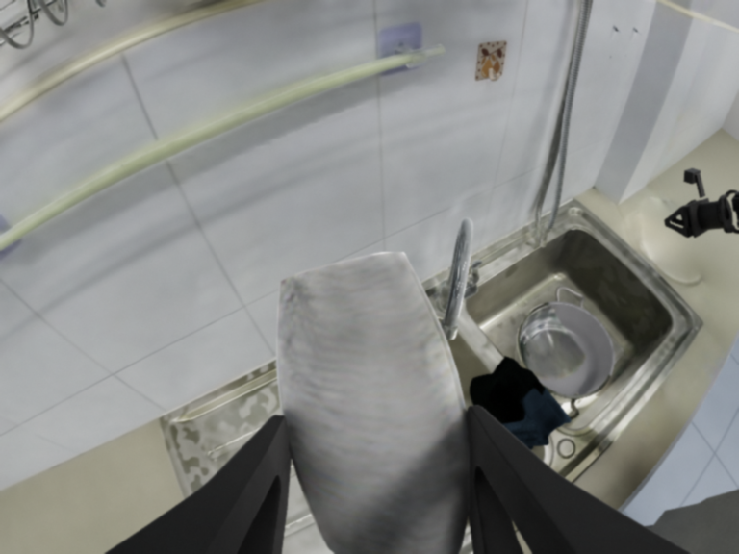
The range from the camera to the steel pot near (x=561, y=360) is 87.0 cm.
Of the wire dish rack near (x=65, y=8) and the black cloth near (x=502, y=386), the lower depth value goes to the wire dish rack.
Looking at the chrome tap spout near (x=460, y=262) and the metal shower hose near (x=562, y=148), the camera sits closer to the chrome tap spout.
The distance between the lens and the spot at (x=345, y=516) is 7.8 cm.
